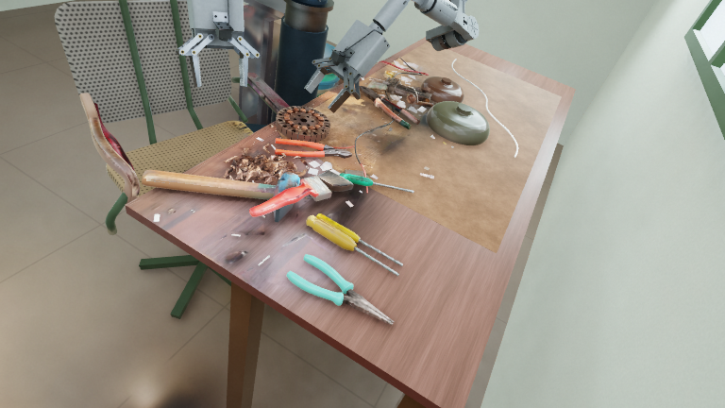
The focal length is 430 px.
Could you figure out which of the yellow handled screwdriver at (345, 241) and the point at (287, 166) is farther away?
That would be the point at (287, 166).
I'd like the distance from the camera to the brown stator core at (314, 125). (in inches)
It's roughly 39.2 inches from the lens.
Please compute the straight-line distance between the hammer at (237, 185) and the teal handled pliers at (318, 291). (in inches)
Roughly 10.1 inches.
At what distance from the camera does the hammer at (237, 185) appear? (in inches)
Roughly 30.3 inches from the viewpoint.
